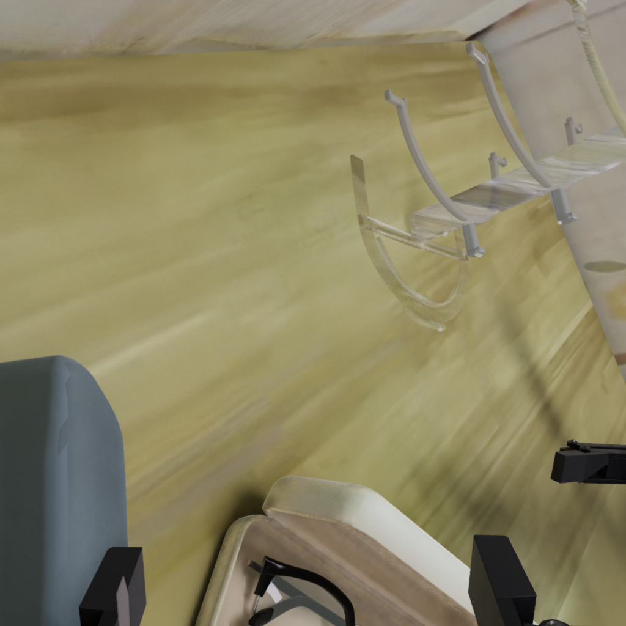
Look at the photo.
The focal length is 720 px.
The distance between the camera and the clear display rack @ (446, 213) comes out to 50 centimeters.
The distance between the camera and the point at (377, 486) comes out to 42 centimeters.
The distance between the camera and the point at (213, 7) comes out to 37 centimeters.
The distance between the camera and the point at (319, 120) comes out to 48 centimeters.
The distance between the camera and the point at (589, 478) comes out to 40 centimeters.
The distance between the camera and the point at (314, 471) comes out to 38 centimeters.
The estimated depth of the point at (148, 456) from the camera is 31 centimeters.
